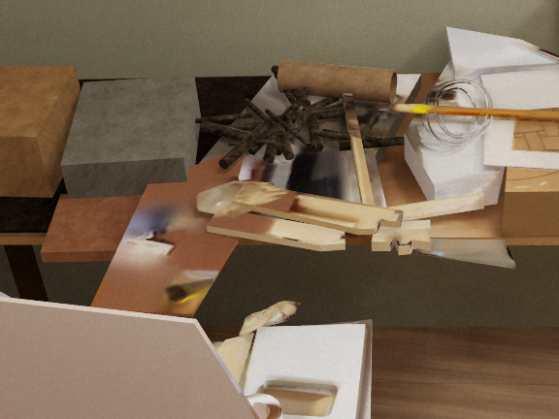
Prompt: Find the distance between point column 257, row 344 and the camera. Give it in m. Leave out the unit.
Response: 1.88

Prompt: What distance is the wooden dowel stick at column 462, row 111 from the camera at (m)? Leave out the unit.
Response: 2.07

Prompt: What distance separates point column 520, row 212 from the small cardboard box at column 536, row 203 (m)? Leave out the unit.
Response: 0.03

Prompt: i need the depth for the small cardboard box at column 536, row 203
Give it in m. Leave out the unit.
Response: 1.90

